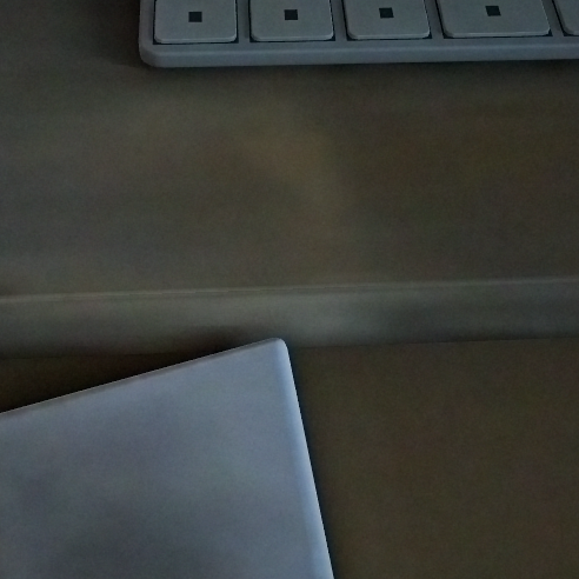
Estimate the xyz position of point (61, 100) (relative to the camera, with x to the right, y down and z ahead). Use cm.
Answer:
(-4.4, -3.6, 17.3)

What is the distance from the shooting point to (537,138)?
6.70 inches

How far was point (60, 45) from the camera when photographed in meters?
0.18

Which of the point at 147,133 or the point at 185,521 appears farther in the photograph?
the point at 147,133

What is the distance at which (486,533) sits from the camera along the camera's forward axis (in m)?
0.14

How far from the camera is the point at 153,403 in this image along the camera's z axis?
0.457 ft

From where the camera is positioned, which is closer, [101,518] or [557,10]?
[101,518]

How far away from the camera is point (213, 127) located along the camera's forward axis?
169 millimetres

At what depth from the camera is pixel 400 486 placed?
0.14 metres

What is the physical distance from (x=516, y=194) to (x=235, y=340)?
0.06m

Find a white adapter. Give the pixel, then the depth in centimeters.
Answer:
(215, 558), 12.4 centimeters

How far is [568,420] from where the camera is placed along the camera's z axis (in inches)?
5.95

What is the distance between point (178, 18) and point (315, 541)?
0.11 meters

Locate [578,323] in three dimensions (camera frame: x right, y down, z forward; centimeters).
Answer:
(5.0, 0.6, 15.9)

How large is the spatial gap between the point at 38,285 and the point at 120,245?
15mm

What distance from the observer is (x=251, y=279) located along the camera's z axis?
14.7 cm

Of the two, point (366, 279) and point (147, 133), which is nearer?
point (366, 279)

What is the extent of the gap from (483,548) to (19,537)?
0.223 feet
